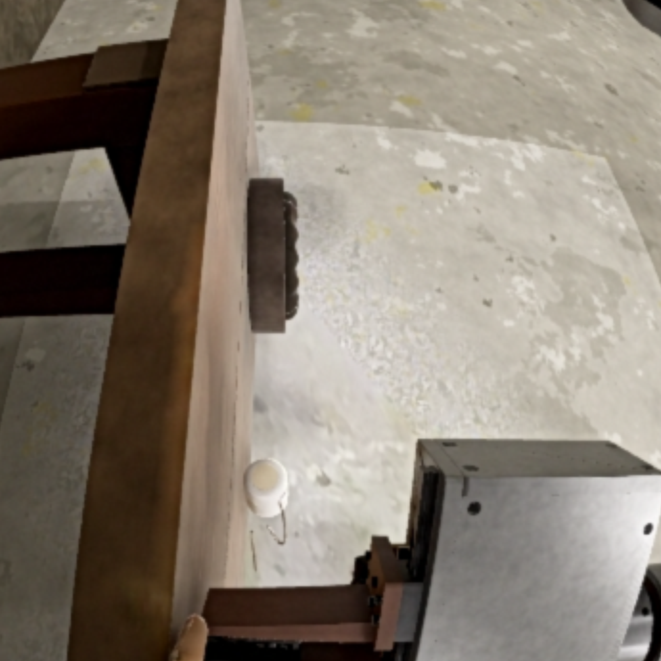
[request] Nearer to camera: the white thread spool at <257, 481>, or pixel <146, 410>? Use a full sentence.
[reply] The nearer to the camera, of the white thread spool at <257, 481> and pixel <146, 410>, is pixel <146, 410>.
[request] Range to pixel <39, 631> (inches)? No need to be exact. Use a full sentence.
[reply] Pixel <39, 631> appears at a camera distance of 19 in.
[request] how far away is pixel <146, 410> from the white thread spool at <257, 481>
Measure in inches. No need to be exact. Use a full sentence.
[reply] Between the white thread spool at <257, 481> and pixel <146, 410>, the distance is 9 in.
